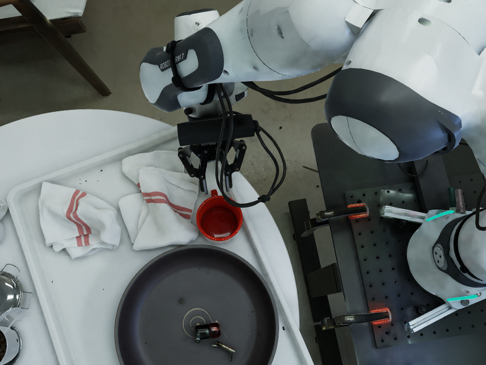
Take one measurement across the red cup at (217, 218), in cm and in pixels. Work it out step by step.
Physical span ≈ 9.2 cm
Endpoints: (200, 205), (236, 233)
Apparent span = √((236 - 200)² + (233 - 205)²) = 46 px
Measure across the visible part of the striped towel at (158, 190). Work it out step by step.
Physical span ≈ 21.4 cm
Endpoints: (158, 150), (158, 247)
Apparent span = 247 - 150 = 97 px
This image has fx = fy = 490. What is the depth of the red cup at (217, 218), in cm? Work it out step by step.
Distance from the camera = focal length · physical span / apparent span = 490 · 9.2 / 46 = 98.0 cm
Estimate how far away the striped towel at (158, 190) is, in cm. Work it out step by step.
Distance from the camera = focal length · physical span / apparent span = 490 · 21.4 / 97 = 108.1 cm
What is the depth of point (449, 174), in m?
1.011
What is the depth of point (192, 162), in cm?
107.0
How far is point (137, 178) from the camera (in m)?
1.025
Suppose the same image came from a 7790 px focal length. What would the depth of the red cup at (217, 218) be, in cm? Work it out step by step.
Distance from the camera = focal length · physical span / apparent span = 7790 · 9.2 / 46 = 1558.0 cm
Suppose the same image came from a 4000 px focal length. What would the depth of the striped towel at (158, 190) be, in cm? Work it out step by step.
Distance from the camera = focal length · physical span / apparent span = 4000 · 21.4 / 97 = 882.5 cm
